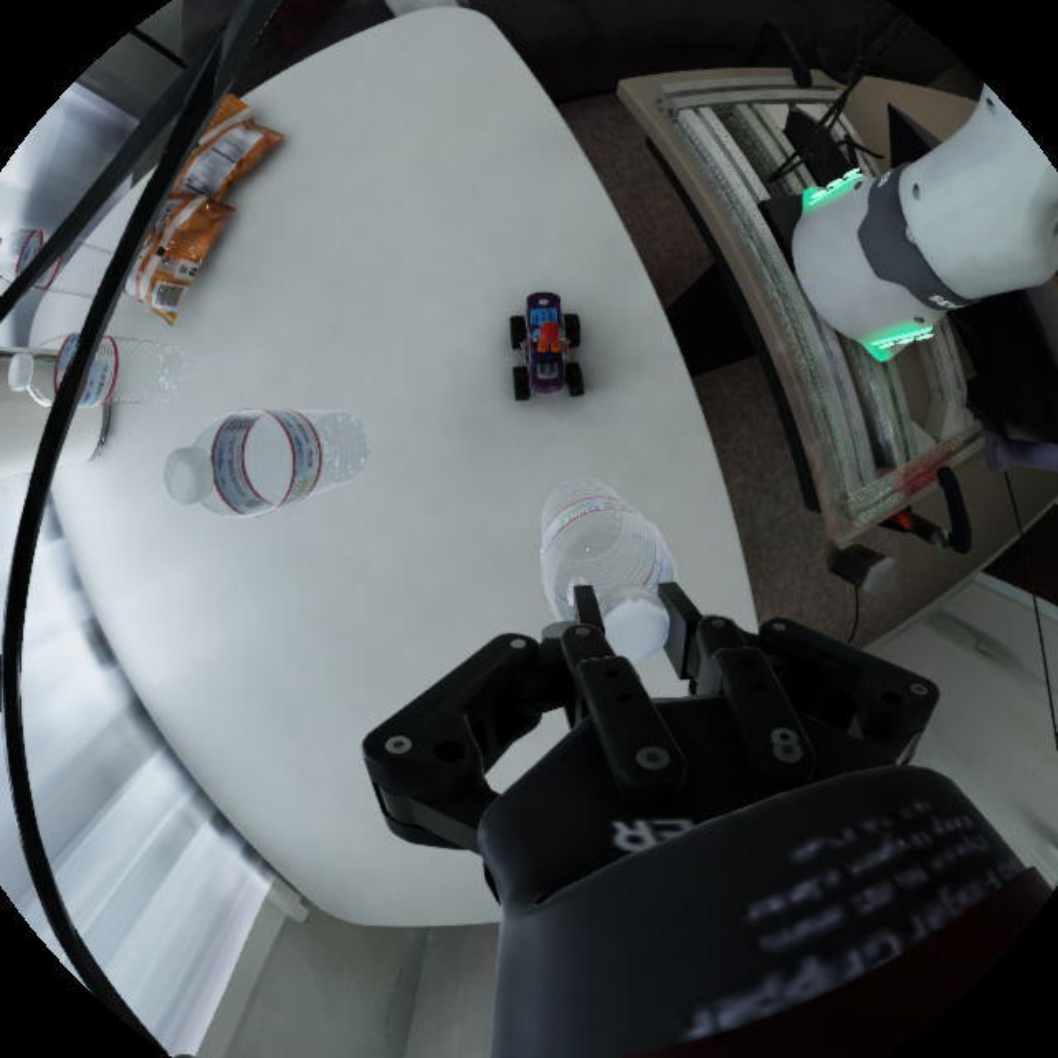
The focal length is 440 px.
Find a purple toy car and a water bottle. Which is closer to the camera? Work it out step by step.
Purple toy car: at (552, 376), depth ≈ 29.5 cm
Water bottle: at (572, 551), depth ≈ 17.9 cm
Compare the depths: 17.9 < 29.5
Closer to the camera: water bottle
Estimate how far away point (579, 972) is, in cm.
2.5
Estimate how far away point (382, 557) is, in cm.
37.2
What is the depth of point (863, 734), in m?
0.07
